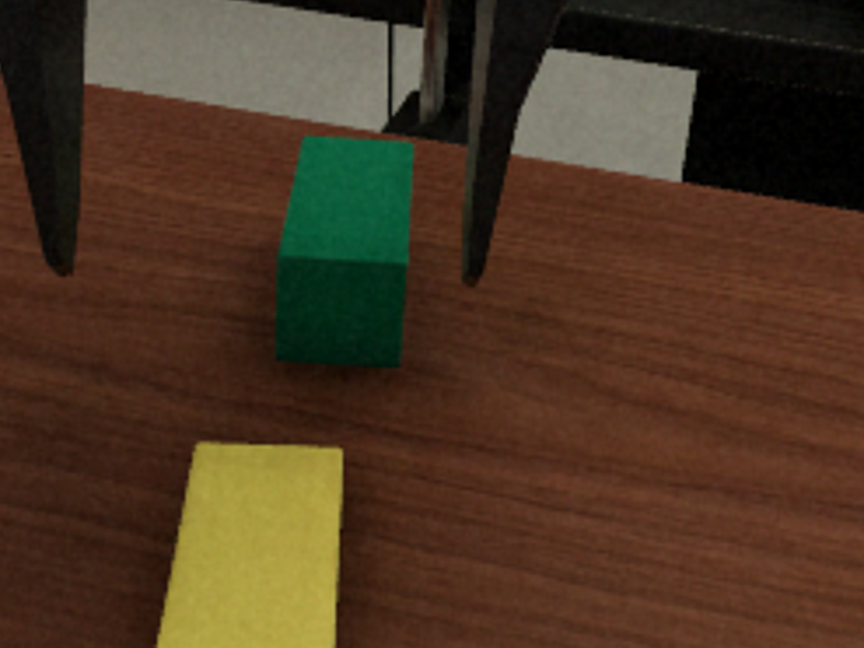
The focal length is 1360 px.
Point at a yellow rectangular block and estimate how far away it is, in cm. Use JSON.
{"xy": [278, 537], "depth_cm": 24.2}
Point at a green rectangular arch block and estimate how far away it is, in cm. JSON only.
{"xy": [327, 306], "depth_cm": 30.6}
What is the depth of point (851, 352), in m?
0.336
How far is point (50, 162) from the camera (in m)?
0.239
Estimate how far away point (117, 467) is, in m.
0.278
